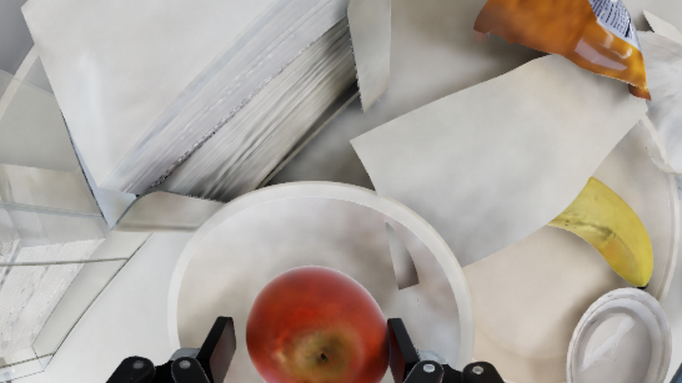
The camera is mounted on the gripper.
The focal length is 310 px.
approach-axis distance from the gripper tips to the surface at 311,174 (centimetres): 5.5
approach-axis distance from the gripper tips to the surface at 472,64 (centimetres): 5.6
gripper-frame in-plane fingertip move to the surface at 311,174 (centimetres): 0.1 to the right, 7.4 up
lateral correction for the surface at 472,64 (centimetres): 11.3 to the right
